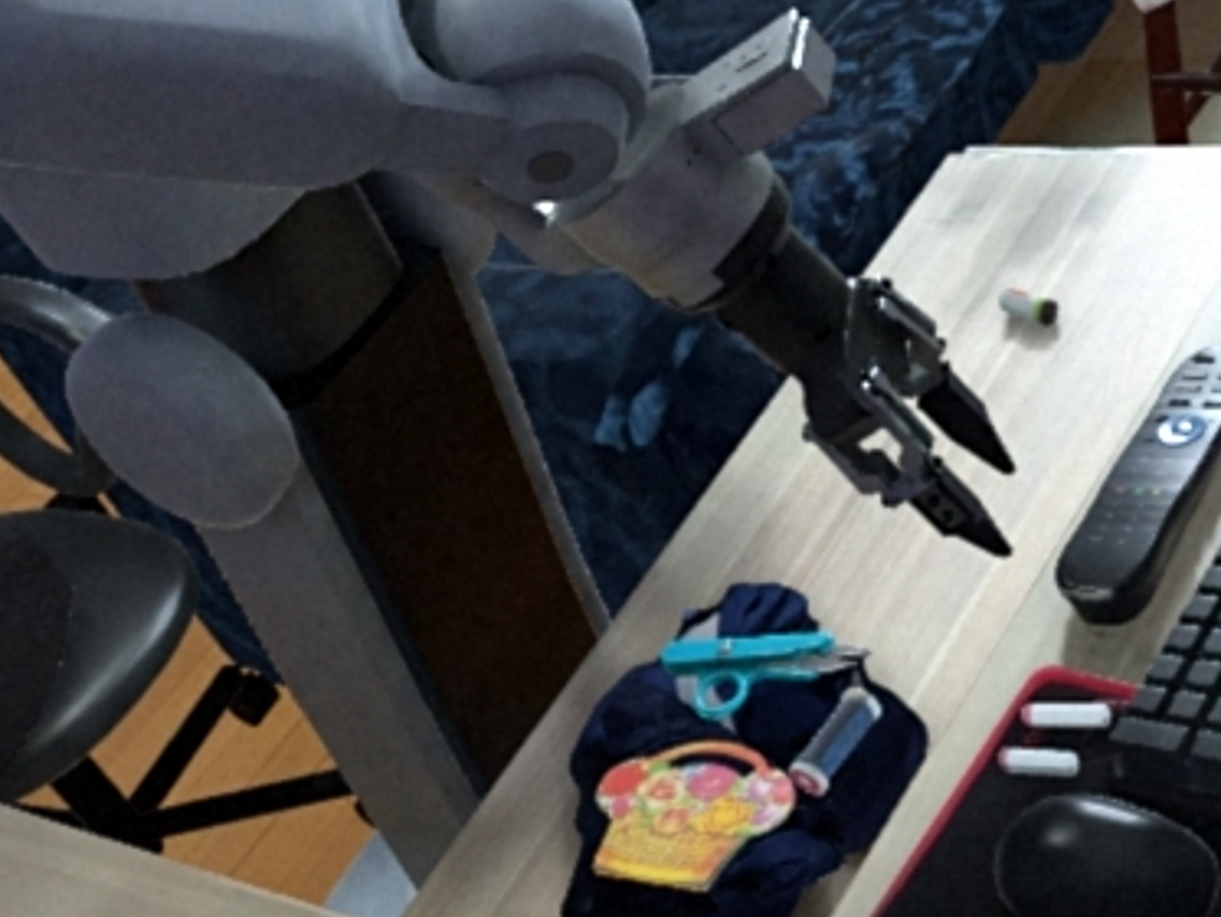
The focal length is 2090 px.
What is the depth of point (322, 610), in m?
1.354
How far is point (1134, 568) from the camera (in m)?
0.964
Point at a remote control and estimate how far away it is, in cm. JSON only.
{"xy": [1153, 479], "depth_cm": 100.7}
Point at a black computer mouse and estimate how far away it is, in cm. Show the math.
Location: (1068, 876)
Opposite edges: (1002, 839), (1211, 908)
Size in the image = sqrt((1211 - 1002)^2 + (908 - 839)^2) = 220 px
Actual size: about 9.1 cm
Distance = focal length * actual size / size in the image = 2090 * 9.1 / 220 = 86.5 cm
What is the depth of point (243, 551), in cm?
134.6
